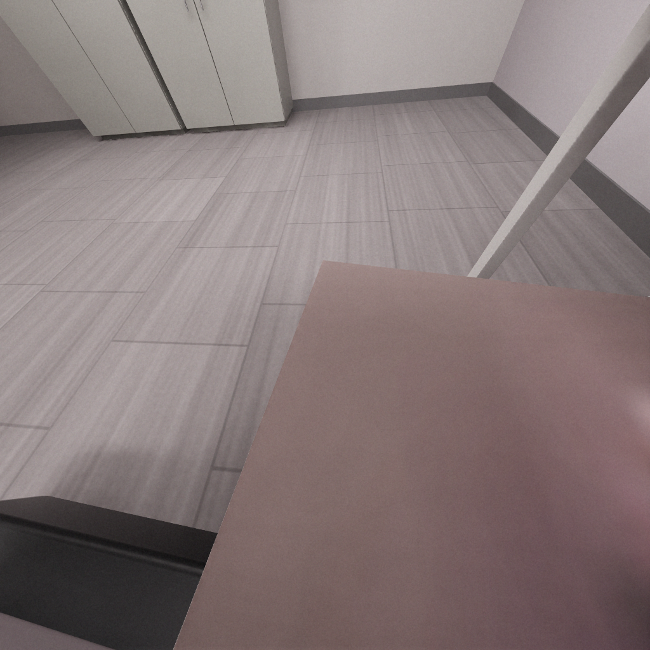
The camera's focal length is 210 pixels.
> The point at (414, 649) — depth (cm)?
9.5 cm
> The point at (261, 257) — depth (cm)?
91.8 cm
> The point at (503, 579) — depth (cm)?
10.3 cm
> The point at (621, 292) — depth (cm)?
68.6 cm
> The point at (263, 630) — depth (cm)?
10.1 cm
